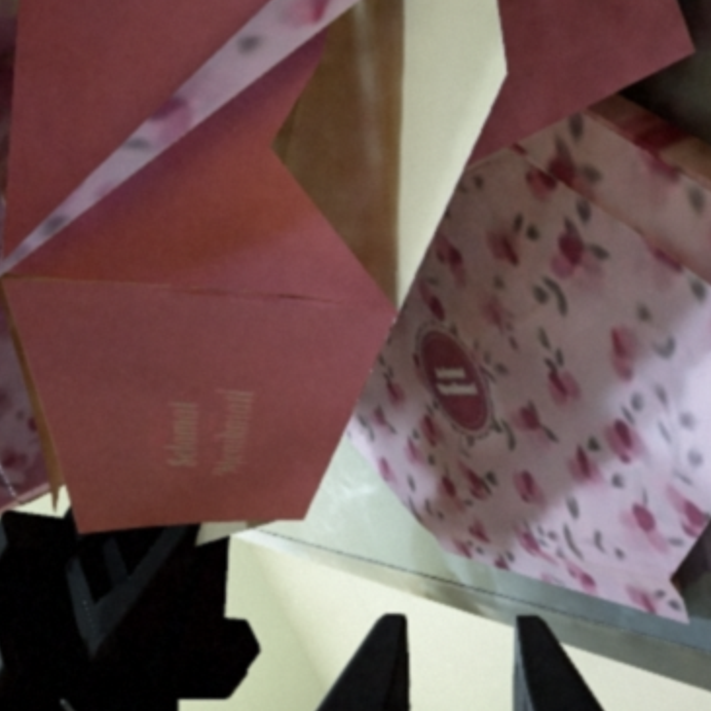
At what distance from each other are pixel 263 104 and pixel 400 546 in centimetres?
30.9

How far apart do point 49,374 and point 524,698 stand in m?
0.133

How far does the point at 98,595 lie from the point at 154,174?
0.698 feet

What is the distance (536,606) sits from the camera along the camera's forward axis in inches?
13.13

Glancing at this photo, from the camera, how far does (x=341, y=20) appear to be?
22.4 centimetres

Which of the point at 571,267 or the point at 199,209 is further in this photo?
the point at 571,267

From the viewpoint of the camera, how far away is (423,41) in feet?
0.505

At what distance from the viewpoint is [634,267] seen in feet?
0.632

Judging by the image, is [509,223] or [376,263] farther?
[509,223]

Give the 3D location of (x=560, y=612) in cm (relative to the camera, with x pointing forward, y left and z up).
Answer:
(31.9, -7.4, -9.3)

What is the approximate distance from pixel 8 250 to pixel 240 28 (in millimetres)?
56

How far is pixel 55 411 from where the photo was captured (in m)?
0.207

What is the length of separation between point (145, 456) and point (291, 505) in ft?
0.194

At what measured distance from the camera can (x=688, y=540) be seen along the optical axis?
21.2 centimetres

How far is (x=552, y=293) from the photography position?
22.3 centimetres

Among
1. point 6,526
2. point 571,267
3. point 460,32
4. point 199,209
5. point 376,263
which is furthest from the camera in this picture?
point 6,526

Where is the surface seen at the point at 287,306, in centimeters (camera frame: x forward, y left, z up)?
(17.0, 1.2, 0.9)

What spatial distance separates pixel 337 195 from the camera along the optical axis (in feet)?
0.745

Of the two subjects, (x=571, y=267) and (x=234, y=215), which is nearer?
(x=234, y=215)

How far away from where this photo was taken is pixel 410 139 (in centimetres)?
16.2

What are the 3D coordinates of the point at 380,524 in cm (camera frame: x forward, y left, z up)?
(45.3, -1.3, -8.5)

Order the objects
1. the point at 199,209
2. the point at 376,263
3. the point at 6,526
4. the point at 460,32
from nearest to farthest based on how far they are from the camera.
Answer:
the point at 460,32, the point at 199,209, the point at 376,263, the point at 6,526

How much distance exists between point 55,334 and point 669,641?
0.196m
